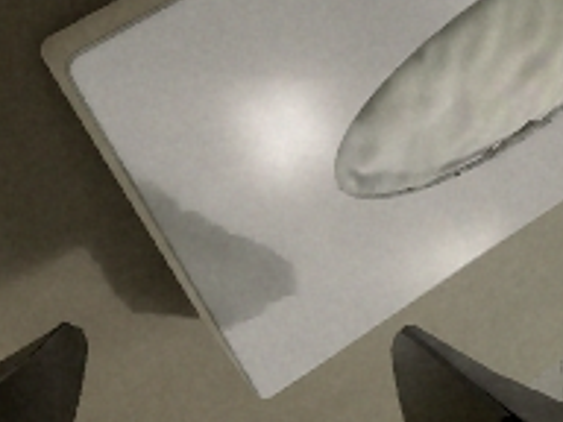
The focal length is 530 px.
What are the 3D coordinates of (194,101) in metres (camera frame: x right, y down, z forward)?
(-0.022, -0.026, 0.135)

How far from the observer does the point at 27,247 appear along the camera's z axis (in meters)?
0.18

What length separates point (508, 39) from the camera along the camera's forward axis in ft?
0.57

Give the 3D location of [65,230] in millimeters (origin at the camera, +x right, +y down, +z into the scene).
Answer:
(-80, 8, 190)

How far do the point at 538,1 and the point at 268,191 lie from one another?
0.10 metres

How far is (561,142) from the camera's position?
204 mm

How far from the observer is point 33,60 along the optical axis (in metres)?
0.17

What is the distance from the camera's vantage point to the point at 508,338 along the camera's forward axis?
0.34 m

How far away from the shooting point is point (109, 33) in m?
0.12

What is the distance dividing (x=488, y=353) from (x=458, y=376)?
0.26 m

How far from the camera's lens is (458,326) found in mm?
316

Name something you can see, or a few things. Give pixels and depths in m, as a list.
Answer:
- white tissue box (458, 101): 0.175 m

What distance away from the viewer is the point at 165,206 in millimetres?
140

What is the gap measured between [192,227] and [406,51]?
78 mm

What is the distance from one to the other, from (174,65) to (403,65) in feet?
0.23
